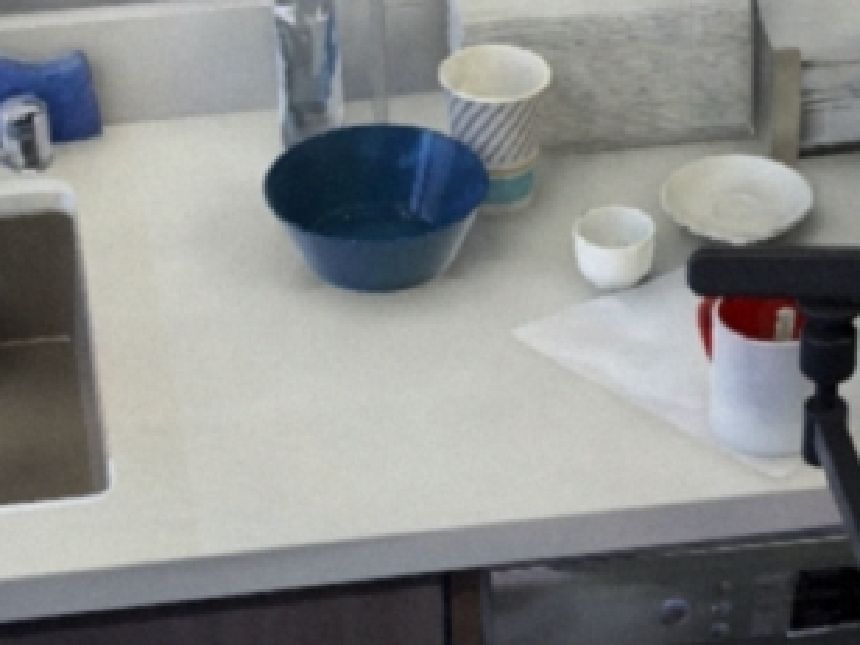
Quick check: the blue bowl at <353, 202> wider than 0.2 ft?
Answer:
Yes.
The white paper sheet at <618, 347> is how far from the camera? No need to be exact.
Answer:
Approx. 10 ft.
